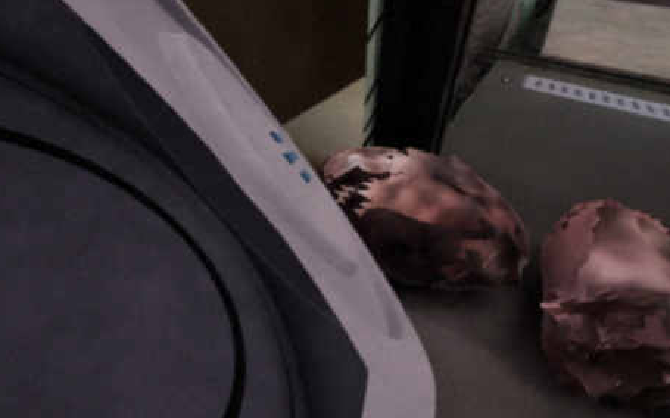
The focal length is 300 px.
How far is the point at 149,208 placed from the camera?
7.3 centimetres

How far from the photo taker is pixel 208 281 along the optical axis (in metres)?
0.073

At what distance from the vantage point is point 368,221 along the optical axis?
0.089 m

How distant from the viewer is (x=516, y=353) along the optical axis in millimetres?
87

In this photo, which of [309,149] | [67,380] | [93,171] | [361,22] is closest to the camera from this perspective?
[67,380]

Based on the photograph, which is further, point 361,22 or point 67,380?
point 361,22

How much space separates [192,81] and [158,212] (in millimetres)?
55

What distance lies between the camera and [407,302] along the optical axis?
4.00 inches

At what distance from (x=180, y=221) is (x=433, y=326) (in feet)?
0.263

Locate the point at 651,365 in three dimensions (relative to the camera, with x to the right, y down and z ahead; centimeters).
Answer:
(7.1, 3.5, 5.9)

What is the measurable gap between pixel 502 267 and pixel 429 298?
3.0 centimetres

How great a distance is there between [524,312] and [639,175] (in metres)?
0.135

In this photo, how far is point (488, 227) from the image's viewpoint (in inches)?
3.11

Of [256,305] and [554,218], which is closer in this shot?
[256,305]

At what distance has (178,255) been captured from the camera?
70 millimetres

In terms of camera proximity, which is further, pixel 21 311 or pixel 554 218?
pixel 554 218

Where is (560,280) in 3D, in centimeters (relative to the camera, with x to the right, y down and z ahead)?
(6.7, 2.1, 8.0)

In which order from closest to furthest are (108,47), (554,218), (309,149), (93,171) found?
(108,47)
(93,171)
(554,218)
(309,149)

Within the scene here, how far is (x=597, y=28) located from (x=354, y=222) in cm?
63.1

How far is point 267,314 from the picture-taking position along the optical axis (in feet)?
0.284

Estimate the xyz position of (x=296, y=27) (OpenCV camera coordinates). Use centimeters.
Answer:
(-3.5, -18.1, 30.6)

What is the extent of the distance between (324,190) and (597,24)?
2.252ft

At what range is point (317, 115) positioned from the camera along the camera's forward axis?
1.859 m
